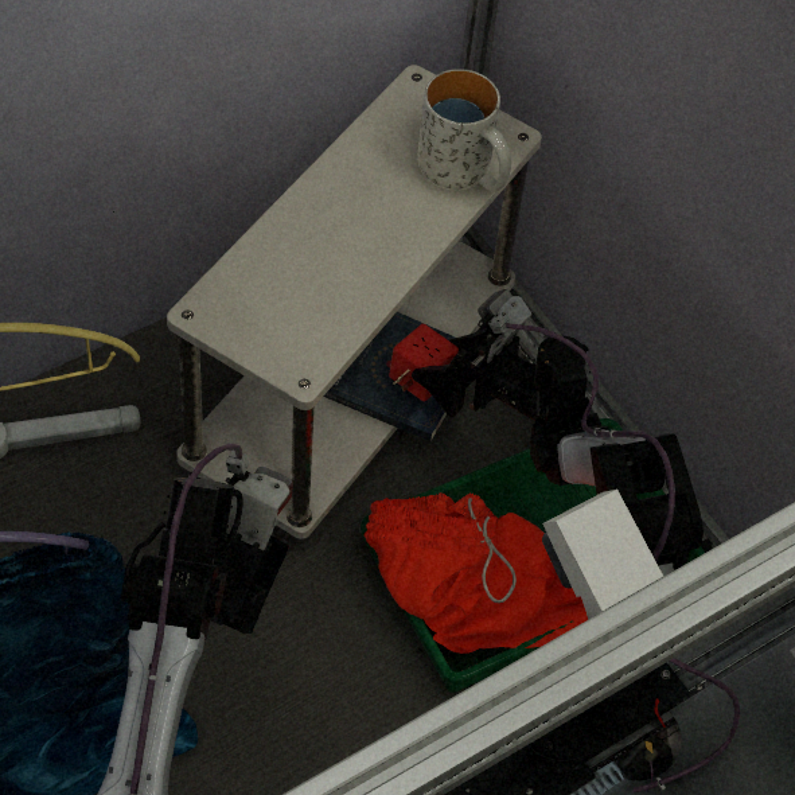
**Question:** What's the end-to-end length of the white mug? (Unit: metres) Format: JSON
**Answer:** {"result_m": 0.14}

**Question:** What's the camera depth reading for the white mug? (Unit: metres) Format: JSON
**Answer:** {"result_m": 2.18}

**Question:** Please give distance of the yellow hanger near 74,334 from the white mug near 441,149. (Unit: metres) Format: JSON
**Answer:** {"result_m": 0.49}

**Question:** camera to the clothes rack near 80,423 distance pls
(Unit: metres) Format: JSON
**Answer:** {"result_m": 2.37}

